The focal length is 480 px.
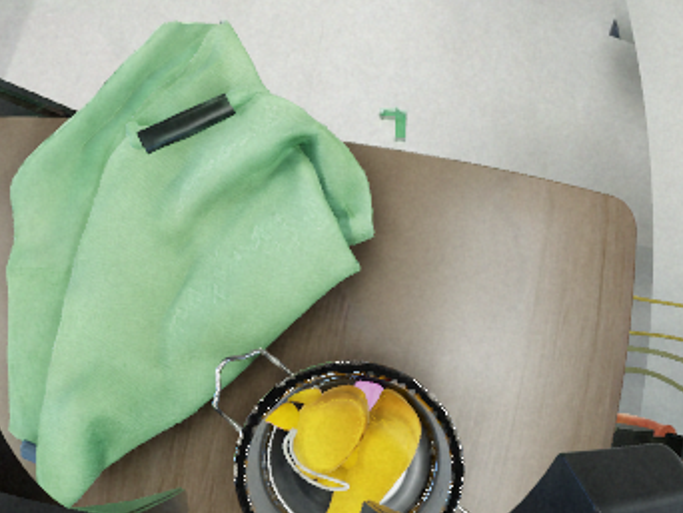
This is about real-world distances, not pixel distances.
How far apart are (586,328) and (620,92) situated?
3.577ft

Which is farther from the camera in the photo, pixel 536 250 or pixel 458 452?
pixel 536 250

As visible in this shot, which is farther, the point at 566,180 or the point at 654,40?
the point at 654,40

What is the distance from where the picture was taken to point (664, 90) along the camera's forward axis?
103.9 centimetres

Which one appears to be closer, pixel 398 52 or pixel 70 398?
pixel 70 398

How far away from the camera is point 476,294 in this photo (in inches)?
9.14

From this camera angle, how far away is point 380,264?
236 mm

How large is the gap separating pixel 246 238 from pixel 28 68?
1.296 meters

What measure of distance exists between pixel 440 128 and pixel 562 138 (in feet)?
0.951

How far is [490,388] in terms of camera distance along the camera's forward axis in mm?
223

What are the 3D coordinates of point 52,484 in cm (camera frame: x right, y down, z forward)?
(-13.6, 10.8, 18.2)

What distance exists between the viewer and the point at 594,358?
224 millimetres

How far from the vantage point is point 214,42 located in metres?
0.250

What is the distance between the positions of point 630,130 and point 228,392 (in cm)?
116.1

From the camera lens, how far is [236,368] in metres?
0.221

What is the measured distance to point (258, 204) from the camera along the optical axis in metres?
0.229

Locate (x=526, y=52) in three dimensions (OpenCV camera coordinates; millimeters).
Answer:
(455, -498, 1054)

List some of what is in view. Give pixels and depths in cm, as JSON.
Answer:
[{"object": "green cloth", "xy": [174, 206], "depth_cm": 22.6}]
